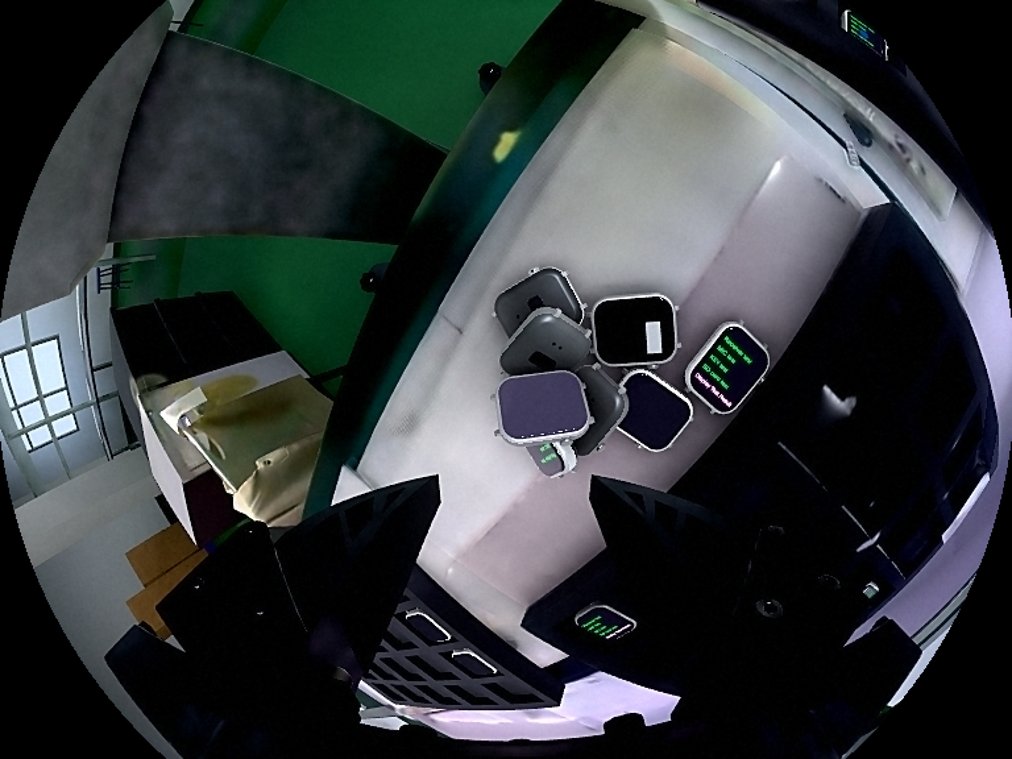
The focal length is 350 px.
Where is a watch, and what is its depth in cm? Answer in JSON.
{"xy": [525, 421], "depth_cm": 16.4}
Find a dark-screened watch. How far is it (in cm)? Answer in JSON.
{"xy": [645, 415], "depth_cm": 17.8}
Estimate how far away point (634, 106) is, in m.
0.145
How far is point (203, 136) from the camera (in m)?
0.088
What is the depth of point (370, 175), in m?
0.205
